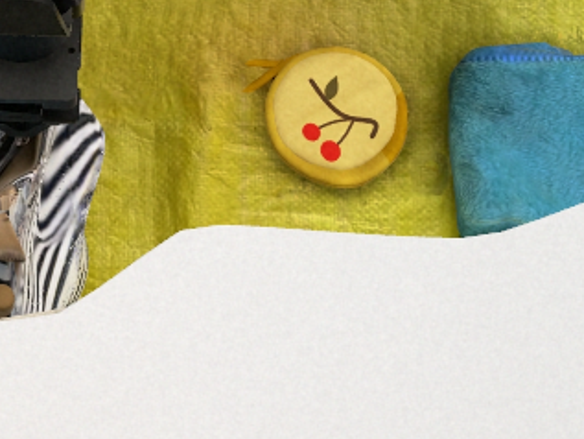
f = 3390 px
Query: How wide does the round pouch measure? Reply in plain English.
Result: The real width of the round pouch is roughly 0.09m.
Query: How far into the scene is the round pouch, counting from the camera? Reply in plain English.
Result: The round pouch is at a depth of 2.25m.
